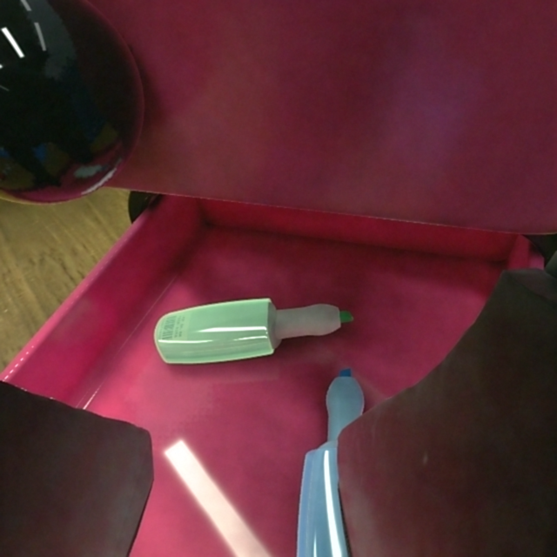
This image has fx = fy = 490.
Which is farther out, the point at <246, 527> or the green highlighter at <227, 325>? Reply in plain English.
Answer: The green highlighter at <227, 325> is the farther one.
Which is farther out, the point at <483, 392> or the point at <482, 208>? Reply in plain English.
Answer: The point at <482, 208> is the farther one.
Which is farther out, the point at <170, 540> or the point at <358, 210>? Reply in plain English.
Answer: The point at <170, 540> is the farther one.
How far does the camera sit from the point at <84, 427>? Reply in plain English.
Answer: I'd say 6.7 centimeters.
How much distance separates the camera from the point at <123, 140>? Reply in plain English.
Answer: Around 6.9 centimeters.
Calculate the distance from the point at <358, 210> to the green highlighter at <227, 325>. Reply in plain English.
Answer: Just about 12.6 centimeters.
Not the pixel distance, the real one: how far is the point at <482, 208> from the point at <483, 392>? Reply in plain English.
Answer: Around 4.4 centimeters, point to point.
